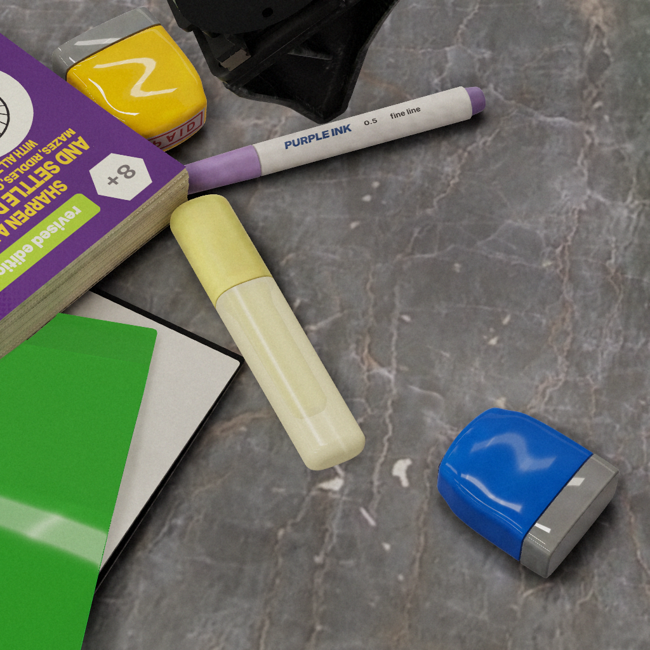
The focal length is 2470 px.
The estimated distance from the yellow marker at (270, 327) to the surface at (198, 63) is 13.7 centimetres.
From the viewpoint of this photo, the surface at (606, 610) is 84.3 centimetres away.
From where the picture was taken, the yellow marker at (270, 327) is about 88.0 centimetres away.
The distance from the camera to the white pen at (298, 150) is 93.0 centimetres.
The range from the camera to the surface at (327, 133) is 93.4 centimetres.
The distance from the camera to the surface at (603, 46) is 98.0 centimetres.
